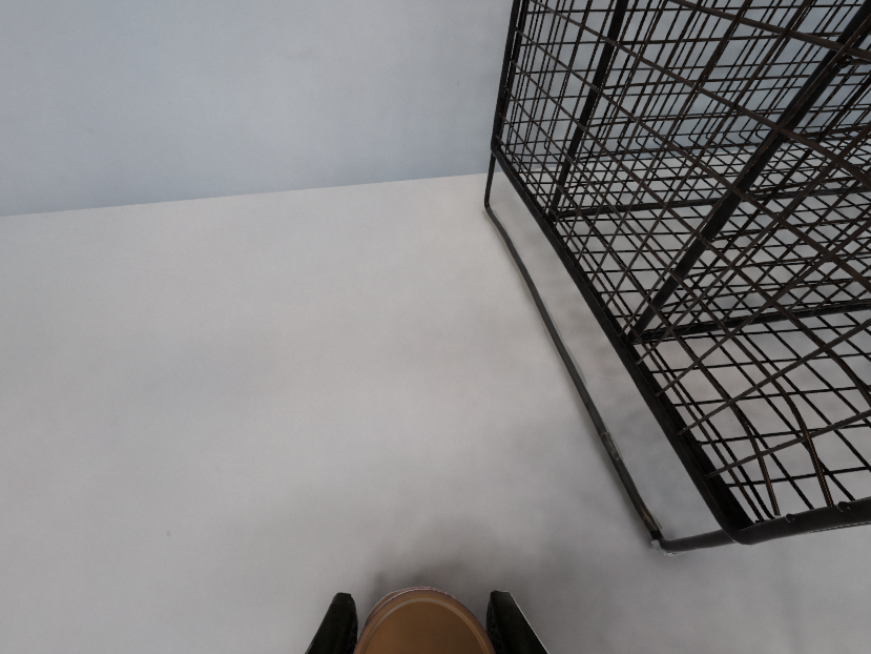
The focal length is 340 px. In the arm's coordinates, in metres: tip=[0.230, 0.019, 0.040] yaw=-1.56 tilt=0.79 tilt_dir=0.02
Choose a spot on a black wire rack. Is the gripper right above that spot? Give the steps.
Black wire rack: pixel (712, 489)
Going straight down, the gripper lands at: (419, 621)
Offset right in the image: about 0.082 m
Offset up in the image: about 0.030 m
Image right, in the arm's axes = (cos(yaw), sin(yaw)) = (cos(-1.56), sin(-1.56)) = (0.011, -1.000)
Image up, in the arm's axes = (-sin(yaw), cos(yaw)) = (1.000, 0.011)
Move = offset right * image right + offset up * image up = 0.082 * (0.011, -1.000) + 0.030 * (1.000, 0.011) = (0.031, -0.082) m
Target = tip + move = (0.230, 0.019) + (0.031, -0.082) = (0.261, -0.063) m
Length of the move = sqrt(0.031^2 + (-0.082)^2) = 0.088 m
Lined up (within 0.02 m)? 0.088 >= 0.02, so no
